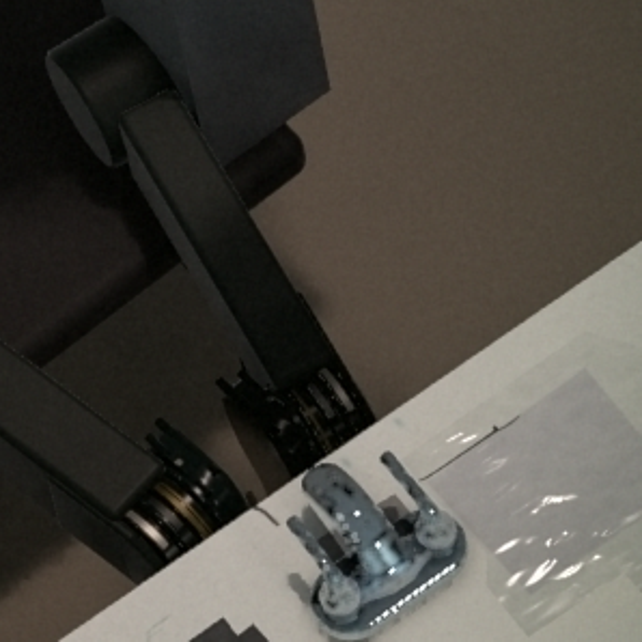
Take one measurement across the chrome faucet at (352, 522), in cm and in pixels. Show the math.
Physical size ≈ 14.0 cm
Edge pixels: (314, 467), (411, 607)
Size in the image = √((411 − 314)² + (607 − 467)²) = 170 px
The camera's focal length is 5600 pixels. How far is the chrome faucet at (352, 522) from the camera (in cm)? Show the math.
Depth = focal length × physical size / size in the image = 5600 × 14.0 / 170 = 461.2 cm
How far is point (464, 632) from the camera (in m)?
4.563
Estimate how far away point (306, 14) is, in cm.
508.4
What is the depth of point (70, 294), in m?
5.146
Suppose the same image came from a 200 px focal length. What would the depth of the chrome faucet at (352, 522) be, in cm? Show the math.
Depth = focal length × physical size / size in the image = 200 × 14.0 / 170 = 16.5 cm
